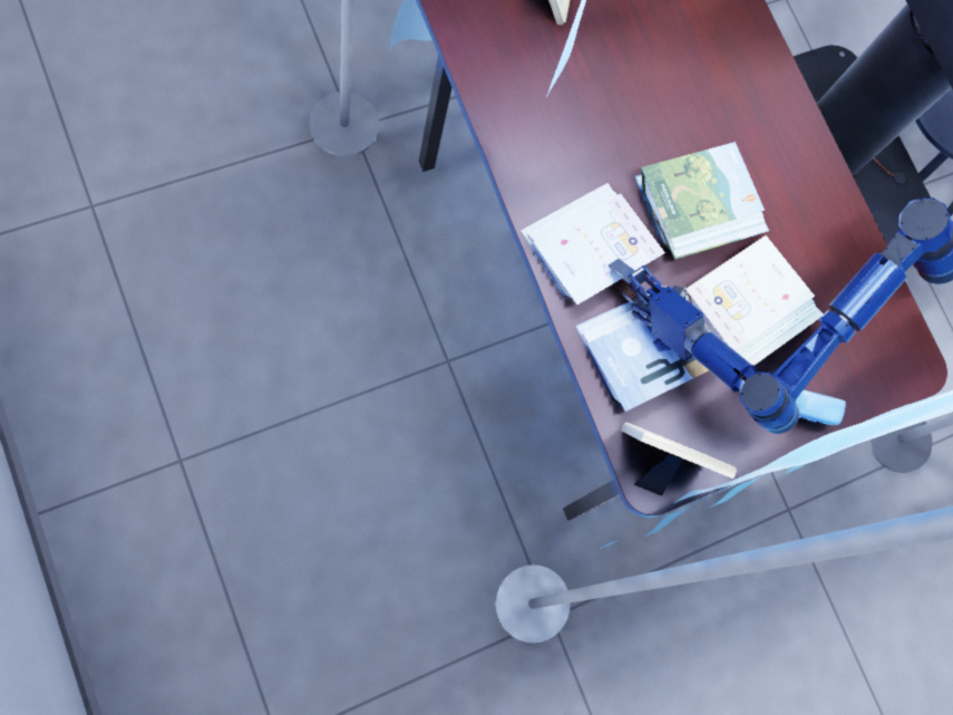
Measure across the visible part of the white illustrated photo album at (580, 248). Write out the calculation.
Physical size ~ 18.1 cm
Opposite edges: (545, 269), (637, 215)
Size in pixels = sqrt((637 - 545)**2 + (269 - 215)**2) = 107 px
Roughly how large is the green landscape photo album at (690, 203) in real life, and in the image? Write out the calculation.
Physical size ~ 18.0 cm
Opposite edges: (653, 215), (753, 184)
Size in pixels = sqrt((753 - 653)**2 + (215 - 184)**2) = 105 px
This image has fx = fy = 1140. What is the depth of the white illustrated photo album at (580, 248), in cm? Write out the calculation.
Depth = focal length * physical size / size in pixels = 1140 * 18.1 / 107 = 192.8 cm
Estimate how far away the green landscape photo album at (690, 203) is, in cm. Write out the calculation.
Depth = focal length * physical size / size in pixels = 1140 * 18.0 / 105 = 195.4 cm
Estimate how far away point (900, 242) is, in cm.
169.7
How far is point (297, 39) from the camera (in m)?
2.71
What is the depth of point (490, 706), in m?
2.36
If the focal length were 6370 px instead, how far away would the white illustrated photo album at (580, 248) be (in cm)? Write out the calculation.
Depth = focal length * physical size / size in pixels = 6370 * 18.1 / 107 = 1077.5 cm
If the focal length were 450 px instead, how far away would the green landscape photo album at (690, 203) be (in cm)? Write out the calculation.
Depth = focal length * physical size / size in pixels = 450 * 18.0 / 105 = 77.1 cm
